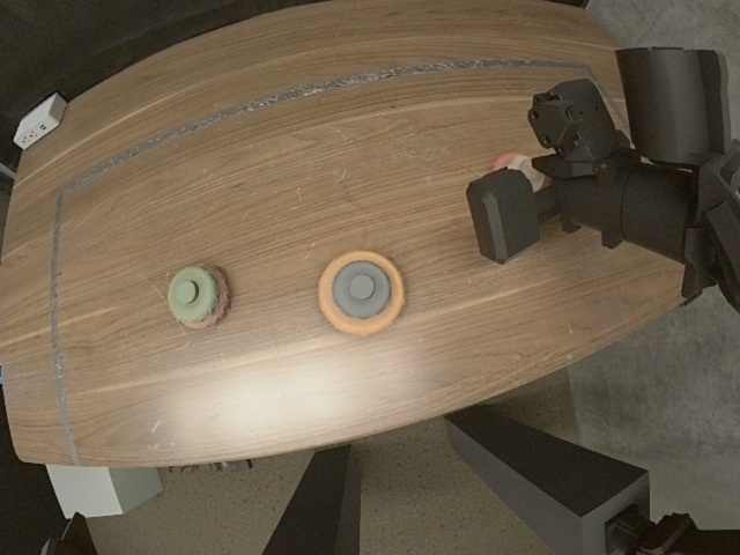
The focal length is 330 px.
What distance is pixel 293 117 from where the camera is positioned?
1.383 ft

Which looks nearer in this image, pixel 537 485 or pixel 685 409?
pixel 537 485

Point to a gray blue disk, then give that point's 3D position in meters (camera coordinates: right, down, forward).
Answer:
(359,282), at (-0.011, 0.005, 0.325)

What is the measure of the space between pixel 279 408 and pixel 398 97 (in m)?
0.440

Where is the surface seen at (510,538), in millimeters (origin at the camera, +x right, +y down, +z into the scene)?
(601, 1115, 1020)

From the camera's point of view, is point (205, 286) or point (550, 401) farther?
point (550, 401)

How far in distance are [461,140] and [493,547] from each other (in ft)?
4.970

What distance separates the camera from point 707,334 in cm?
50.3

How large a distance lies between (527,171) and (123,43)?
0.753 meters

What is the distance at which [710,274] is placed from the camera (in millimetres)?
121

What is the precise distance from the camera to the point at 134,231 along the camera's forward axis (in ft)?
1.252

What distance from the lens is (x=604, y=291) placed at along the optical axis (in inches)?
14.69

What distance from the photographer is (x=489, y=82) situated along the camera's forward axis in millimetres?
446

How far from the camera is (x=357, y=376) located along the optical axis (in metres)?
0.348

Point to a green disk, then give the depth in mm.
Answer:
[198, 300], 328 mm

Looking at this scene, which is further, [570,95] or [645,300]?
[645,300]

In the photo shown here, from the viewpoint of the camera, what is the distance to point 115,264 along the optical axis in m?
0.371

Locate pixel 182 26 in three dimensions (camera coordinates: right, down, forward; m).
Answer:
(-0.363, -0.486, 0.437)

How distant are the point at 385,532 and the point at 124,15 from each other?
171.1 centimetres
